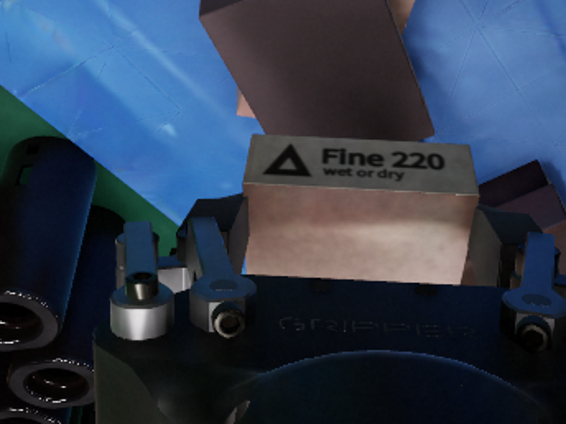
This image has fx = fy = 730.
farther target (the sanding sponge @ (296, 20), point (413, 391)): sanding sponge @ (296, 20)
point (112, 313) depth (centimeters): 11.9
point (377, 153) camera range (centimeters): 21.7
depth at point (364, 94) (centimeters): 32.3
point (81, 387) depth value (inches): 15.6
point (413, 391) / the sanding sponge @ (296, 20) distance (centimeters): 23.2
